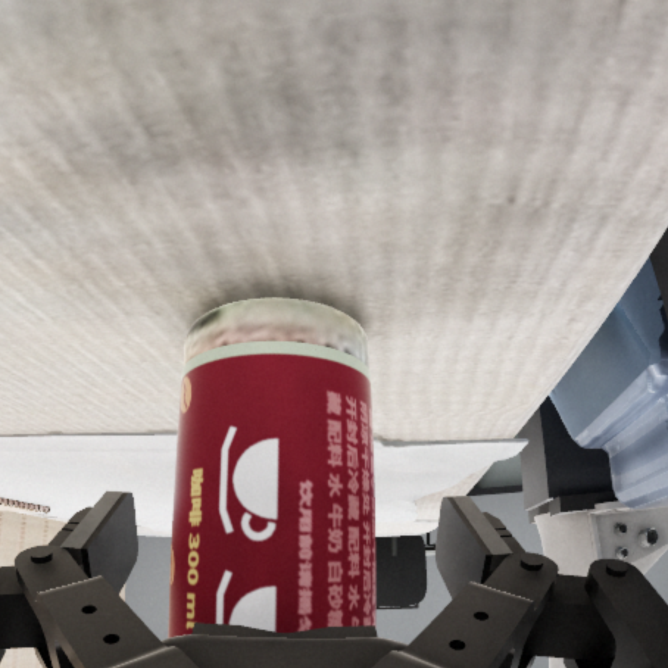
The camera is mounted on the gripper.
Compute the depth of the red bottle at (x=253, y=424) in camera coordinates. Reply in plain English. -> It's roughly 12.1 centimeters from the lens.
Which one is closer up, the surface at (x=293, y=203) or the surface at (x=471, y=308)? Reply in plain English. -> The surface at (x=293, y=203) is closer to the camera.
Which one's further back, the surface at (x=197, y=514) or the surface at (x=642, y=71)? Reply in plain English. -> The surface at (x=197, y=514) is further.
How far from the camera would you say the surface at (x=374, y=393) is? Reply in plain English. -> Approximately 21.5 centimeters.
Work out whether the surface at (x=13, y=177) or the surface at (x=64, y=280) is the more distant one. Reply in plain English. -> The surface at (x=64, y=280) is deeper.
Length of the straight line joining the surface at (x=471, y=308) and the surface at (x=642, y=71)? Reply in plain English. -> Straight line: 8.6 centimeters.
I'd like to know the distance between the surface at (x=13, y=177) and the red bottle at (x=253, y=424). Reply in plain English. -> Looks like 7.4 centimeters.
